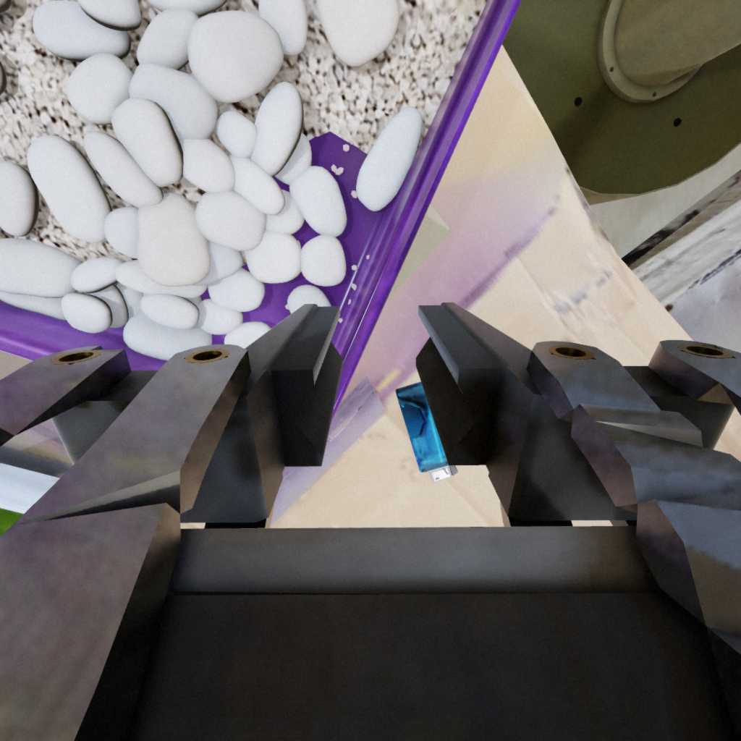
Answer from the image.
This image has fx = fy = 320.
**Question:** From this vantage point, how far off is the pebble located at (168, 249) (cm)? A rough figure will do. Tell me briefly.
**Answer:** 15 centimeters.

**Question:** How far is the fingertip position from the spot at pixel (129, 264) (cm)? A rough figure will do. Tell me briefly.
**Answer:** 15 centimeters in a straight line.

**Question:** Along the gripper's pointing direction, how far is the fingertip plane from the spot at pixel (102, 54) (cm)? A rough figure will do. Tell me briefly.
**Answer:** The spot at pixel (102, 54): 7 centimeters.

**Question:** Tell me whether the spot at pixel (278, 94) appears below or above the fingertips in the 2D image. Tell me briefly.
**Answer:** In the 2D image, the spot at pixel (278, 94) is above the fingertips.

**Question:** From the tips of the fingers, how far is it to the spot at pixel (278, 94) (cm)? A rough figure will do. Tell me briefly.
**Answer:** 13 centimeters away.

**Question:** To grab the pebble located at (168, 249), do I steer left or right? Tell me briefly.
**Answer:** The pebble located at (168, 249)? left.

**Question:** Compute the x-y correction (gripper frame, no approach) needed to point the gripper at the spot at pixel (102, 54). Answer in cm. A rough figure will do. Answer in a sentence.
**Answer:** It's 11 centimeters left and 10 centimeters up in the gripper's frame.

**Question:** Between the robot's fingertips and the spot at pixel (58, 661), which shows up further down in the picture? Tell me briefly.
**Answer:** The spot at pixel (58, 661) is further down in the picture.

